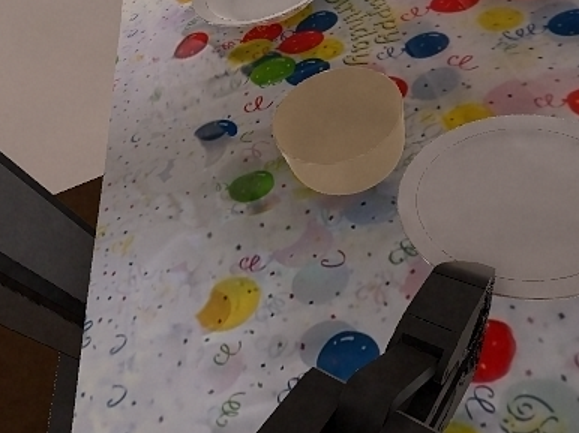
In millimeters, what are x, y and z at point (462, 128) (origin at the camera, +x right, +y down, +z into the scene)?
(129, -66, 344)

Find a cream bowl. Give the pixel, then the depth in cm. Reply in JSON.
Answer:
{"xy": [359, 128], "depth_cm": 43.1}

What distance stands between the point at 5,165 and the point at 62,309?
0.186 metres

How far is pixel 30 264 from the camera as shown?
21.90 inches

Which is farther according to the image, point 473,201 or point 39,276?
point 39,276

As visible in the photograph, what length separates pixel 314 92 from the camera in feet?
1.377

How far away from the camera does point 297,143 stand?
1.420ft

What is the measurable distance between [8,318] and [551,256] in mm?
598

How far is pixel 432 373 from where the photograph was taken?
0.646 ft

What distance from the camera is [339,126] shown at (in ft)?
1.439

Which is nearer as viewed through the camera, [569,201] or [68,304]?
[569,201]

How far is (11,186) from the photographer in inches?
22.03

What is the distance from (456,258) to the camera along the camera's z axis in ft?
0.925

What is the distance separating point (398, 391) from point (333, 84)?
0.309 metres

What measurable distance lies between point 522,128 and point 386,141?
0.096m

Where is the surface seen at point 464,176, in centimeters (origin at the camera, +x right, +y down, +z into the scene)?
(12.3, -2.9, 32.5)

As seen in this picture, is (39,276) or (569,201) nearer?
(569,201)

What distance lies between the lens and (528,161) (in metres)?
0.318
